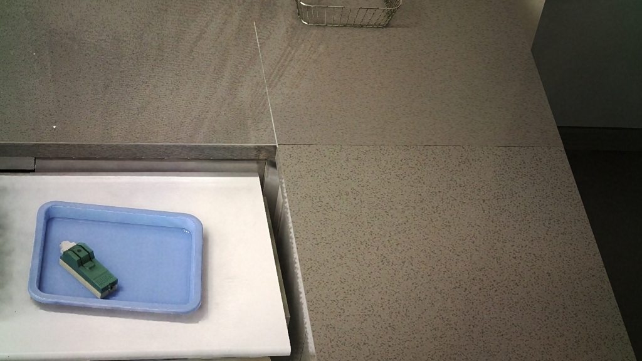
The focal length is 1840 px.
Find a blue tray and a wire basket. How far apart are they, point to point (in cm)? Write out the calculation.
Blue tray: at (123, 245), depth ≈ 356.9 cm
Wire basket: at (299, 10), depth ≈ 397.1 cm
Difference in the image plane ≈ 59.8 cm
Depth difference = 397.1 - 356.9 = 40.2 cm
Total distance = √(difference in the image plane² + depth difference²) = √(59.8² + 40.2²) = 72.1 cm
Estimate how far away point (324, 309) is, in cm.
339.0
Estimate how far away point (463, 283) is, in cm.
348.9
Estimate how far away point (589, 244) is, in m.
3.618
